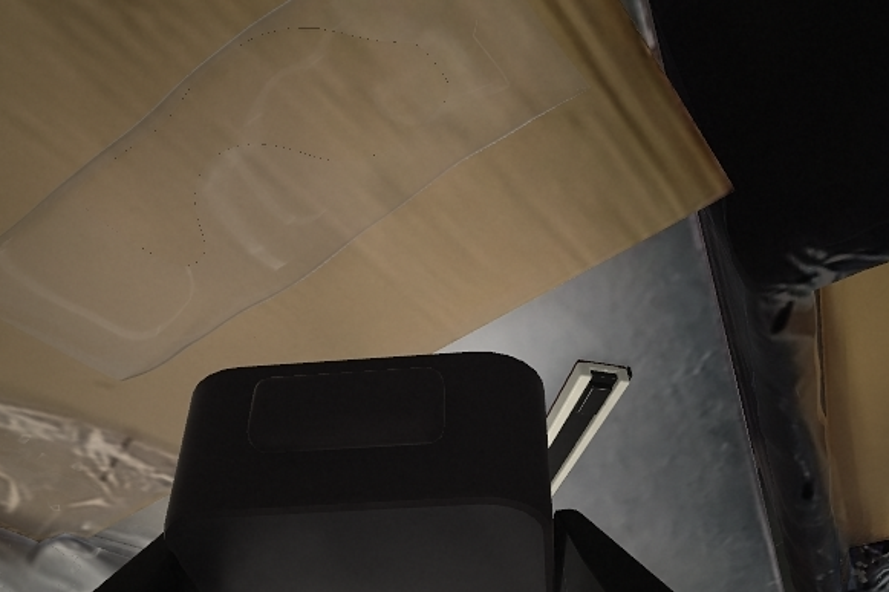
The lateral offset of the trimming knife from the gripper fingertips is 7 centimeters right.
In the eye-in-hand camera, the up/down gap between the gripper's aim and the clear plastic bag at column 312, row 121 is 3 centimeters up.
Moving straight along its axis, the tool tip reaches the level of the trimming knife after 18 centimeters.
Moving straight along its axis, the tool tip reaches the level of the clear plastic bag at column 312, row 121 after 12 centimeters.
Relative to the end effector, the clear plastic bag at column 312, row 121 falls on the left.
